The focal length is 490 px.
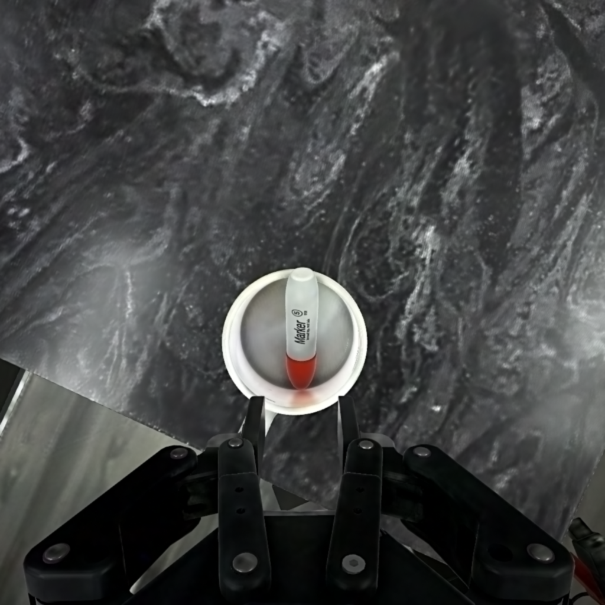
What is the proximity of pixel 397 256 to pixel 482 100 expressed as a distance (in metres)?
0.146

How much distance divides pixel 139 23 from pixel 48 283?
227 mm

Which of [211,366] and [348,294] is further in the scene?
[211,366]

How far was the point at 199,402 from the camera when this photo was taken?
40.1 centimetres

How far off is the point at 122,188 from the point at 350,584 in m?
0.368

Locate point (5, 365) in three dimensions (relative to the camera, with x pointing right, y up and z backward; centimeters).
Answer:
(-83.6, -17.7, -137.4)

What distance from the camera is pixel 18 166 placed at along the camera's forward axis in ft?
1.318

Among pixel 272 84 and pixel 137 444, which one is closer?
pixel 272 84

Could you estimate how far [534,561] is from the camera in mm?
117

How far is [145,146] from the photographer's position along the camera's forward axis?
40.1 cm

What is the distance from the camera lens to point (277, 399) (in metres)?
0.329

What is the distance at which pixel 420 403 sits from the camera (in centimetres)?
40.0

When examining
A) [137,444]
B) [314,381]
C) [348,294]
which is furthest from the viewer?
[137,444]

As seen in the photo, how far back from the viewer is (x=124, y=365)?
401mm

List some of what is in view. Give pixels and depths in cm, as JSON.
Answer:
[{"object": "red capped marker pen", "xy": [303, 308], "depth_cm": 30.0}]

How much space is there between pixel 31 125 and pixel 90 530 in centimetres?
38.1

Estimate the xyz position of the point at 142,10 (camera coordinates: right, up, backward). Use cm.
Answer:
(-13.2, 24.1, -40.2)

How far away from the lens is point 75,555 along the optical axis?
12.0 cm
